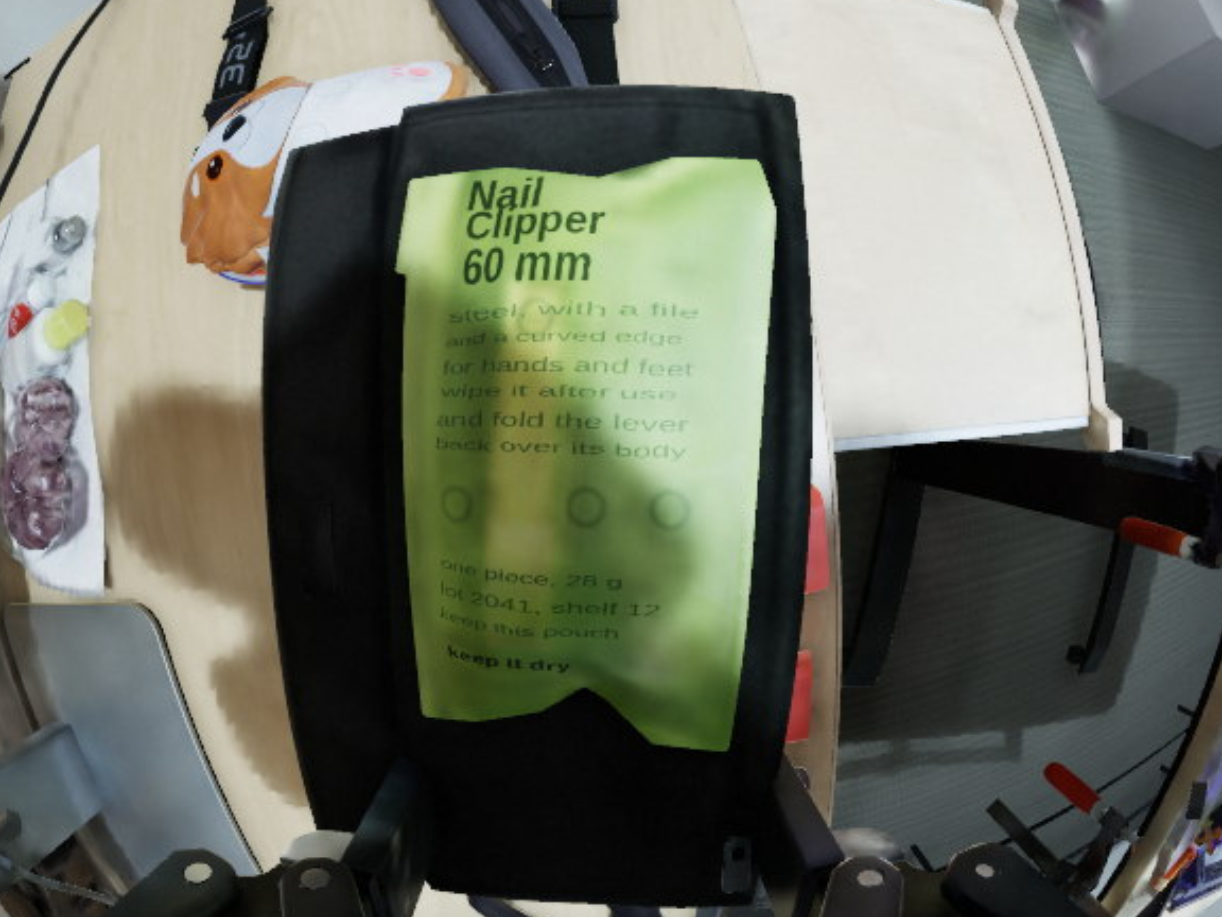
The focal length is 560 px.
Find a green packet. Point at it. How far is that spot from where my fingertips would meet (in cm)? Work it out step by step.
Where the fingertips would meet: pixel (592, 782), depth ~ 11.0 cm
Green packet: pixel (612, 310), depth ~ 7.7 cm
Forward = object depth - fingertip depth = 7.7 - 11.0 = -3.3 cm
Right of the fingertips ~ 0.2 cm
Down from the fingertips ~ -9.2 cm
Straight-line distance = sqrt(forward**2 + right**2 + down**2) = sqrt((-3.3)**2 + 0.2**2 + (-9.2)**2) = 9.8 cm
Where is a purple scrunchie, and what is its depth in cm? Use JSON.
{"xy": [24, 470], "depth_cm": 20.6}
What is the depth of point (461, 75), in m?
0.188
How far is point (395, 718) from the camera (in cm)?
10.0
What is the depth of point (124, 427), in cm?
23.0
